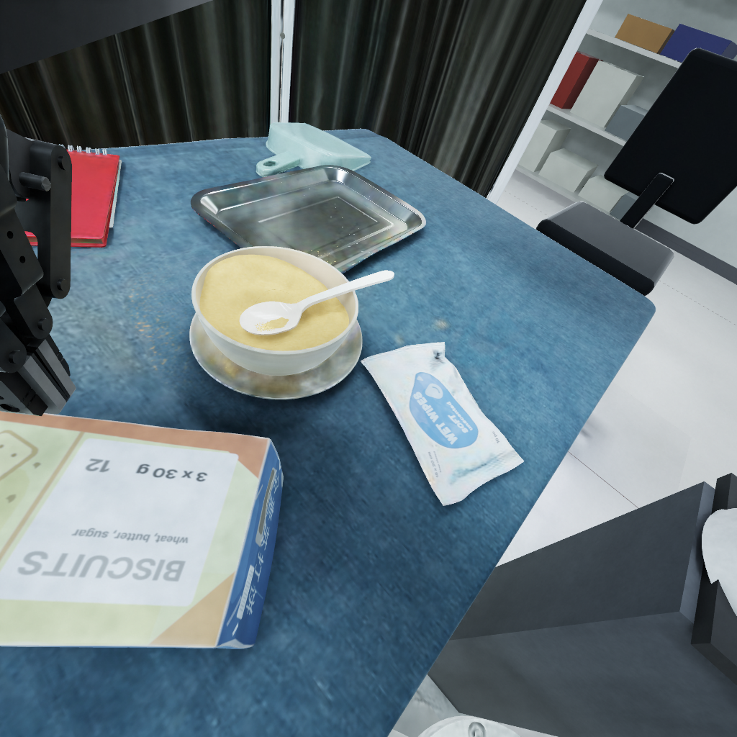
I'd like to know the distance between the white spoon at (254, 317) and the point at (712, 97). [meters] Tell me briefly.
Just about 1.748 metres.
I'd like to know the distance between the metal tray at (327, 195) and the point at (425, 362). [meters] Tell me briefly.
Just about 0.310 metres.
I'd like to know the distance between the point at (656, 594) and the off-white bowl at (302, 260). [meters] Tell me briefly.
Just about 0.384 metres.
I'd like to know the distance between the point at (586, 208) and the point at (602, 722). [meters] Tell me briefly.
Just about 1.637 metres.
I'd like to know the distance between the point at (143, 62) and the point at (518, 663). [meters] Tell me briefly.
Just about 0.956 metres.
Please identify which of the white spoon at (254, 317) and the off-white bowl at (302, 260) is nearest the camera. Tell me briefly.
Looks like the white spoon.
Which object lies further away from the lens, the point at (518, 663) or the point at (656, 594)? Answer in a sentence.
The point at (518, 663), it's more distant.
